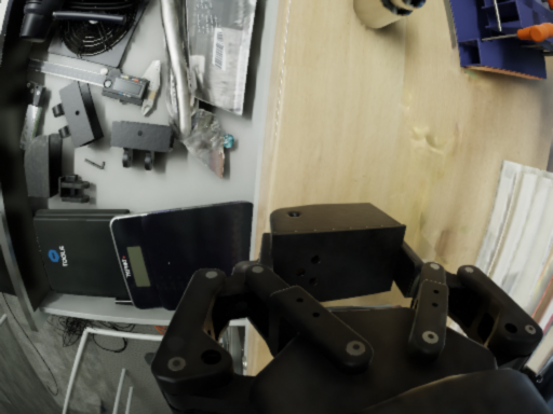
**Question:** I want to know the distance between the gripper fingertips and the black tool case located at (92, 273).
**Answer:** Around 347 mm, I'd say.

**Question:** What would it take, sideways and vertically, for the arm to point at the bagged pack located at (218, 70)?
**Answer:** Shift 105 mm left and 130 mm up.

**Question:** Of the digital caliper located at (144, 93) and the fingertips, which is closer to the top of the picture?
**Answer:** The digital caliper located at (144, 93) is closer to the top edge than the fingertips.

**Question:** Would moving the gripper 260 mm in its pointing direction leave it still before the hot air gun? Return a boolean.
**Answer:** False

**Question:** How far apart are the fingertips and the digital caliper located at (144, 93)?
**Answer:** About 285 mm straight-line.

